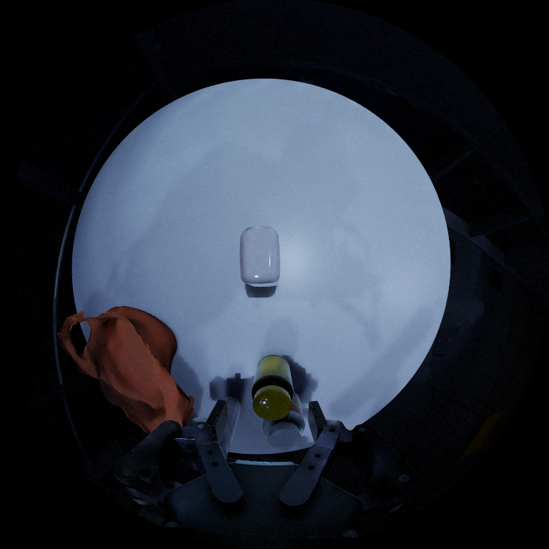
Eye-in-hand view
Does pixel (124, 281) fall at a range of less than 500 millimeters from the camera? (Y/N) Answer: Y
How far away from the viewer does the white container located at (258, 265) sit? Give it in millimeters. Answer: about 186 millimeters
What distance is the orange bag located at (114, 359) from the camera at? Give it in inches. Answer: about 9.8 inches
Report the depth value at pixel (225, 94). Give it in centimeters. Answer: about 32.4 centimeters
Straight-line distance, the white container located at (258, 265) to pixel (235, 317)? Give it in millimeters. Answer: about 124 millimeters
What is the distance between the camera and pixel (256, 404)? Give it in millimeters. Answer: about 162 millimeters
